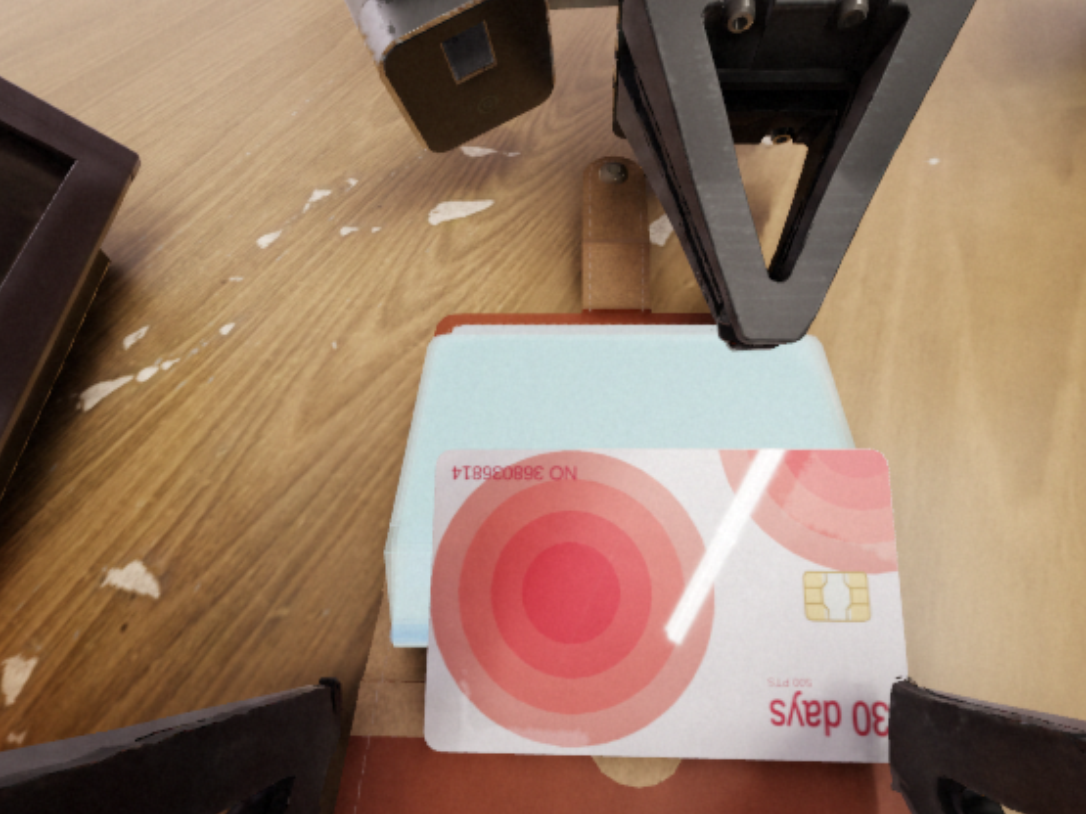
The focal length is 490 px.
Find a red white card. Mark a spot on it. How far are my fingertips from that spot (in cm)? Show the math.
Where the fingertips would meet: pixel (608, 728), depth ~ 7.9 cm
Red white card: pixel (760, 615), depth ~ 8.8 cm
Ahead = object depth - fingertip depth = 8.8 - 7.9 = 0.9 cm
Right of the fingertips ~ 2.8 cm
Down from the fingertips ~ -1.4 cm
Straight-line distance = sqrt(ahead**2 + right**2 + down**2) = sqrt(0.9**2 + 2.8**2 + (-1.4)**2) = 3.3 cm
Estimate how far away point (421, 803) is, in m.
0.084
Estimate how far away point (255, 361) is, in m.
0.138
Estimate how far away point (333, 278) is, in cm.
15.4
